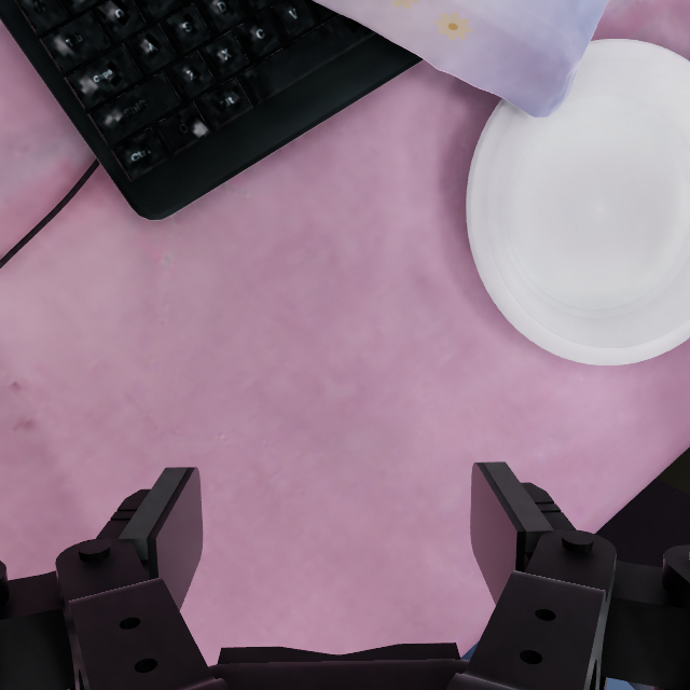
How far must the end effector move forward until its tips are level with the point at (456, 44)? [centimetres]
19.9 centimetres
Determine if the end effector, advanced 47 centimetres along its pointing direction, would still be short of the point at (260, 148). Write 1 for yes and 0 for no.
0
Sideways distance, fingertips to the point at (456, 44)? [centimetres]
right by 5.8 centimetres
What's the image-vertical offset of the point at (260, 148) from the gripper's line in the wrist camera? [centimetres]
up by 9.7 centimetres
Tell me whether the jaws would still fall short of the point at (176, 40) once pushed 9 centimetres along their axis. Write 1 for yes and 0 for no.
1
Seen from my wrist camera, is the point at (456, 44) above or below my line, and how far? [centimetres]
up by 14.3 centimetres
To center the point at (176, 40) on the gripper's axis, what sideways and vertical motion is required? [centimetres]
left by 7.5 centimetres / up by 14.6 centimetres
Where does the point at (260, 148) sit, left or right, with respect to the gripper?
left
